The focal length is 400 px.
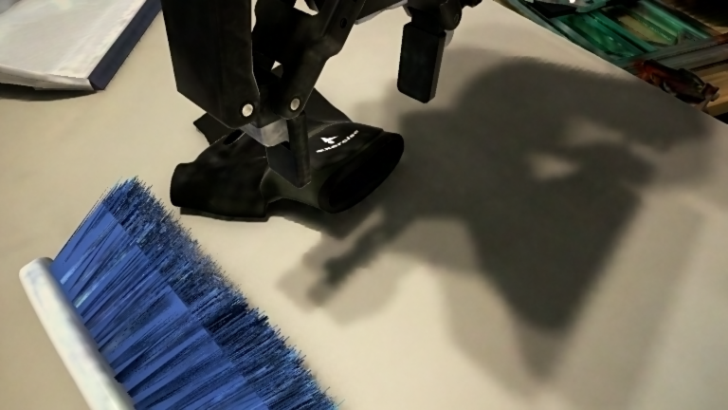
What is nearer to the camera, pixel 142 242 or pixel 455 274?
pixel 142 242

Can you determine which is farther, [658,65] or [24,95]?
[658,65]

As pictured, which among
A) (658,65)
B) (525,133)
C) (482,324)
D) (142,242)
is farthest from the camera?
(658,65)

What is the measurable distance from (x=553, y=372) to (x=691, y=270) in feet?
0.37

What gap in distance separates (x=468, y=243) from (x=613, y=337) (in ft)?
0.29

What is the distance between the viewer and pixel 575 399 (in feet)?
0.62

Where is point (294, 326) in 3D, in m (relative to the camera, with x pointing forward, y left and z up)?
(0.215, 0.037, -0.065)

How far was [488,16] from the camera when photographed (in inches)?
17.15

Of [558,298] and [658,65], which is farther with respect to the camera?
[658,65]

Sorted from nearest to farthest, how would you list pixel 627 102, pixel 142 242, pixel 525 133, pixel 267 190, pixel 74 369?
pixel 74 369, pixel 142 242, pixel 267 190, pixel 525 133, pixel 627 102

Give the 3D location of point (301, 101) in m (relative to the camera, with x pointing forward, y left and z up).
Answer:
(0.137, 0.021, 0.035)

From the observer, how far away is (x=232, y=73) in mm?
110

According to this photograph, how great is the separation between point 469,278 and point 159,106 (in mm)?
288

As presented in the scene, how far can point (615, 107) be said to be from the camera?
0.33m

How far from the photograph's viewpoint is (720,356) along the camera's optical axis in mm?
202

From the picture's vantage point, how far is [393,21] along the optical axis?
1.417 ft

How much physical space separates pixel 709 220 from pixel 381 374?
0.23 metres

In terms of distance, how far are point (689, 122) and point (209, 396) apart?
0.38m

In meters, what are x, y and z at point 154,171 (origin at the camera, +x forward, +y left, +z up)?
(0.292, 0.153, 0.024)

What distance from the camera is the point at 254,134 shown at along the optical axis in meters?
0.14

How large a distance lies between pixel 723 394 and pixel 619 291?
60mm

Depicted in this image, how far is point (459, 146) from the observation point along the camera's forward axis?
30.4 cm

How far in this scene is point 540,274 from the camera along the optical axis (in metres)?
0.23
